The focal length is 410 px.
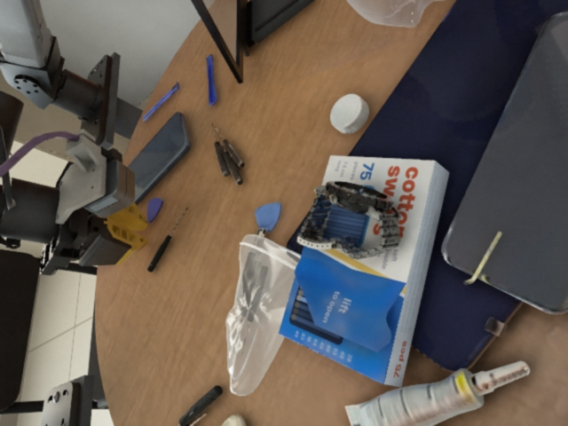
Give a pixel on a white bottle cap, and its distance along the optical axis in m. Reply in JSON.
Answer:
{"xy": [345, 114], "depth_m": 0.329}

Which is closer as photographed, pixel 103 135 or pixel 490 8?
pixel 490 8

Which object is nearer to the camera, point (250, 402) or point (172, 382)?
point (250, 402)

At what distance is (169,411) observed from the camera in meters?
0.38

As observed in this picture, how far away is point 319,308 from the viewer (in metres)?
0.26

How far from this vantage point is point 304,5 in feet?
1.38

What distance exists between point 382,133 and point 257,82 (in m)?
0.19

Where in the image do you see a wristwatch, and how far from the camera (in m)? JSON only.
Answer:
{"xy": [373, 203], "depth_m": 0.234}

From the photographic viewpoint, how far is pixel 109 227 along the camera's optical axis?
42.3 centimetres

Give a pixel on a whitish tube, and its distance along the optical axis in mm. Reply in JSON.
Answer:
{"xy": [425, 403], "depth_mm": 221}

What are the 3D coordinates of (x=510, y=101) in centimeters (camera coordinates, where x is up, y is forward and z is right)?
(6.4, 24.0, 13.1)

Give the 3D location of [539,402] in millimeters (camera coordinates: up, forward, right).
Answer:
(-93, 203, 125)

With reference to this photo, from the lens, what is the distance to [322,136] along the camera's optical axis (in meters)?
0.35

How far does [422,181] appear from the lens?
25.0 cm

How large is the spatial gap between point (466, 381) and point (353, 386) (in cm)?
7.8

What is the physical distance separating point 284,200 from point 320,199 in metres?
0.09

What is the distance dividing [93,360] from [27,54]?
2.559 feet

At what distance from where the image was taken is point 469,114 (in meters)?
0.26

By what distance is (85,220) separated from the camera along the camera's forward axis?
40.3cm

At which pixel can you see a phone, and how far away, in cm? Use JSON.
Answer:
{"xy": [148, 162], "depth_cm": 52.8}
